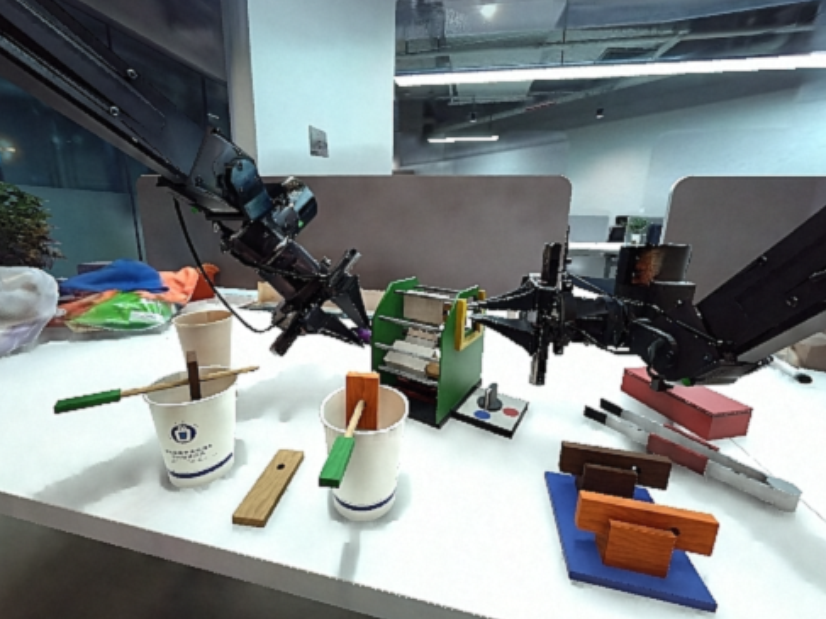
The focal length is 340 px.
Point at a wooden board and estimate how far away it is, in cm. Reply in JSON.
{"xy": [258, 516], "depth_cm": 26.1}
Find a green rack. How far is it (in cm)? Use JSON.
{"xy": [462, 399], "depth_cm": 43.3}
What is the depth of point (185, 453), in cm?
28.5
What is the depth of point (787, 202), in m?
0.683
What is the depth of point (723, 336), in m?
0.261
